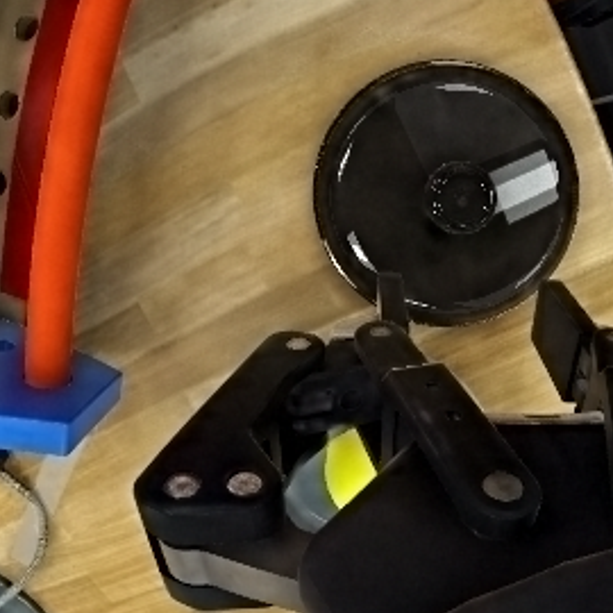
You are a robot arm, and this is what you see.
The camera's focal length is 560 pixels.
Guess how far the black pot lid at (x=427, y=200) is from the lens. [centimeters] 21.8cm.
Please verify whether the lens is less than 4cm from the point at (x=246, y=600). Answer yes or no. No.
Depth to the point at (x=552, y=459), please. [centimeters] 8.7cm.
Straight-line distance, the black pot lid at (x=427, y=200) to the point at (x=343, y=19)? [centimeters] 9.7cm.
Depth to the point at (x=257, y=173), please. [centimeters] 25.6cm.
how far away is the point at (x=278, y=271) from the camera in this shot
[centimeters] 26.6cm.
